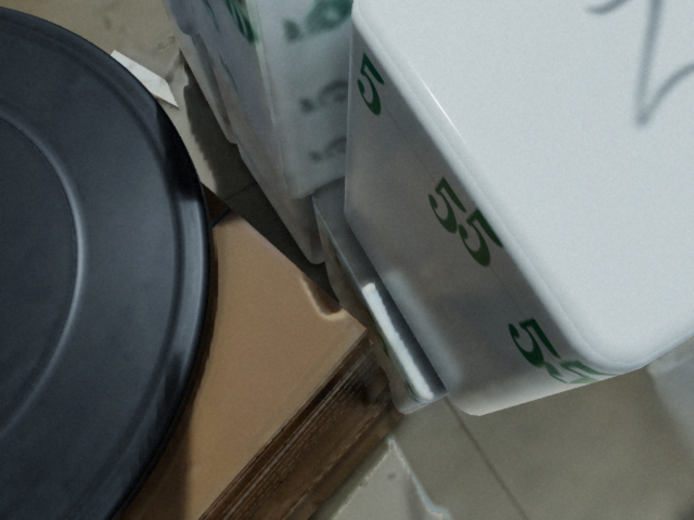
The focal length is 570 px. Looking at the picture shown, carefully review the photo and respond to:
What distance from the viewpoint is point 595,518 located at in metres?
0.454

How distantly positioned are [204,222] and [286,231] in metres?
0.198

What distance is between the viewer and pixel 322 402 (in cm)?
34.5

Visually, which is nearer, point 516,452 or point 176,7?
point 176,7

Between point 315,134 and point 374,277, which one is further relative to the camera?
point 374,277

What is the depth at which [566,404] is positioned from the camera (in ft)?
1.584

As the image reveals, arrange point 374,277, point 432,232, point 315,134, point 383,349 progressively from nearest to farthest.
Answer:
1. point 432,232
2. point 315,134
3. point 374,277
4. point 383,349

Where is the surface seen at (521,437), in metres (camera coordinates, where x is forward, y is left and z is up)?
(0.474, -0.144, -0.146)

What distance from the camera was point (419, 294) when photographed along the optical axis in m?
0.265

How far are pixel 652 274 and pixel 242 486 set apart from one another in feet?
0.823

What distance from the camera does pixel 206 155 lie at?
55.3cm

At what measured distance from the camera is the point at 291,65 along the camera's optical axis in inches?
9.14

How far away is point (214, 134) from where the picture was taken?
56.1cm

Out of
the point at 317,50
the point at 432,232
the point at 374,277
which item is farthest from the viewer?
the point at 374,277

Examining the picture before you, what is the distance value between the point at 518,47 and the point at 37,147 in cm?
29.4

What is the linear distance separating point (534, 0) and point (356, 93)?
68 mm

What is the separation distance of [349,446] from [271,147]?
0.256 meters

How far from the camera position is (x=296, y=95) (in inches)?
9.93

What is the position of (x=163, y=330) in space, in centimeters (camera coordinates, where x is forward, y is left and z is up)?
(31.2, 10.0, -3.9)

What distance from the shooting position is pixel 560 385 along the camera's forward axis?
17.9cm

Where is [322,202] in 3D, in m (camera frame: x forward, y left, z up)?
(0.342, 0.015, 0.035)

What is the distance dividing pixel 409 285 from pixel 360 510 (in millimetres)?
259
